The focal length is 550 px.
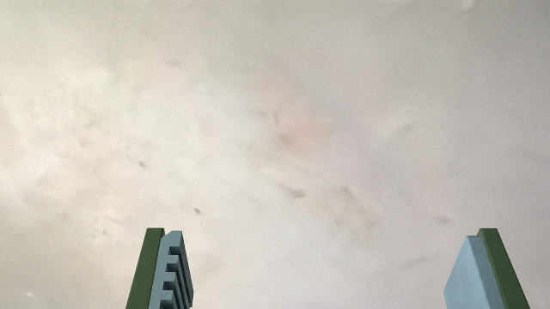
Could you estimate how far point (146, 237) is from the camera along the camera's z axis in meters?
0.113

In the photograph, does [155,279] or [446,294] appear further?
[446,294]

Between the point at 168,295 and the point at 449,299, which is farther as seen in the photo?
the point at 449,299

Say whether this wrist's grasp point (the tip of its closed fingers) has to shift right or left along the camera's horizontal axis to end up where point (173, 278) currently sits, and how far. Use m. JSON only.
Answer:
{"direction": "left", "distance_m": 0.029}

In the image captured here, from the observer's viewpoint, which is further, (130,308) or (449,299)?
(449,299)

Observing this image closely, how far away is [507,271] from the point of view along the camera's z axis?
0.107 metres

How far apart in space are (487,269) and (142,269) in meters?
0.067

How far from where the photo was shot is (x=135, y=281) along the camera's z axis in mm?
105

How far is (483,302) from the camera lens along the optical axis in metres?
0.105

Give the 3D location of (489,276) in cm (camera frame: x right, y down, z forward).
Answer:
(4.1, 2.4, 10.7)

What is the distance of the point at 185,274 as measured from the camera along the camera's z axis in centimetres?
11.8

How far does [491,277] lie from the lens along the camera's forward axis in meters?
0.107

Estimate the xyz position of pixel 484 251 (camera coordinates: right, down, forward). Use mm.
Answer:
(42, 19, 111)

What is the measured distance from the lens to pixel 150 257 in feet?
0.358

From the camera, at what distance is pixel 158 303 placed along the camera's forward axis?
0.335ft

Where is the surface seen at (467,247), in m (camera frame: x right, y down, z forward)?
(0.039, 0.019, 0.113)

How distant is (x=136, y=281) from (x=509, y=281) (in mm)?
71

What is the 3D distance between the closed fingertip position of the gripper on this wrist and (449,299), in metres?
0.031

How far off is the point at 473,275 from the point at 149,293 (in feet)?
0.208

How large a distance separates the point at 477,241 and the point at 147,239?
67 millimetres

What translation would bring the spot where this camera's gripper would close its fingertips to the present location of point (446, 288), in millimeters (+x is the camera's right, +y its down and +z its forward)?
(30, 7, 5)

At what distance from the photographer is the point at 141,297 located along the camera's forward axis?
103mm

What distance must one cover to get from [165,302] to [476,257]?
6.1 centimetres
